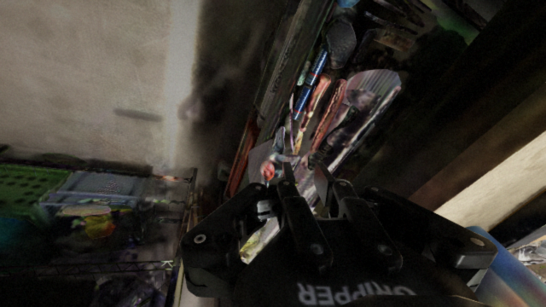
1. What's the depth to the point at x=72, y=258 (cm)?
Maybe 104.7 cm.
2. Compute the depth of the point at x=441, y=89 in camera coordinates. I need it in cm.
The camera is 15.7 cm from the point at x=441, y=89.
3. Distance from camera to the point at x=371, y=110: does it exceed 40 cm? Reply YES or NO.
NO
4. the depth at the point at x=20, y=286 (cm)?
58.6 cm or so.
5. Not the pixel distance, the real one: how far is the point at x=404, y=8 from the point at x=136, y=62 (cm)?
Approximately 98.6 cm.
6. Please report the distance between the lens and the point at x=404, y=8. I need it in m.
0.195 m from the camera.
